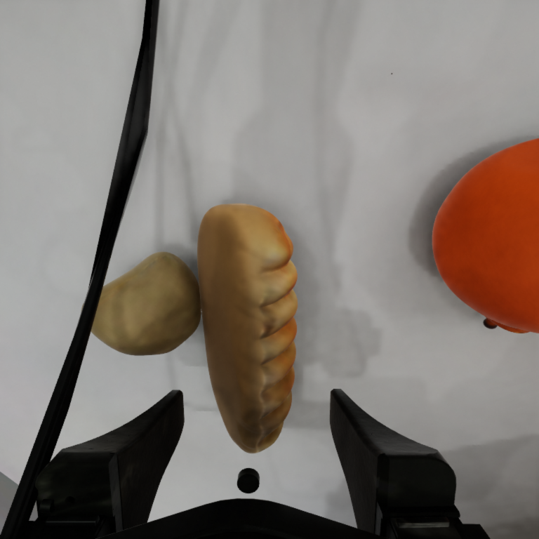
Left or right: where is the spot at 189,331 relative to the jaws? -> left
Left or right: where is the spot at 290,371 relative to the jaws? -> right
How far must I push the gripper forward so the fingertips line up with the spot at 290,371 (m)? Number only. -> 0.006
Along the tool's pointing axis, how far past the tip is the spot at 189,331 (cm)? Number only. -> 0.8
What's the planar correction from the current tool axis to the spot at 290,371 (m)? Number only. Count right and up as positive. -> (0.019, 0.019)
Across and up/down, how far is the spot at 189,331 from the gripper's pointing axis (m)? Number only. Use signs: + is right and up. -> (-0.038, 0.042)
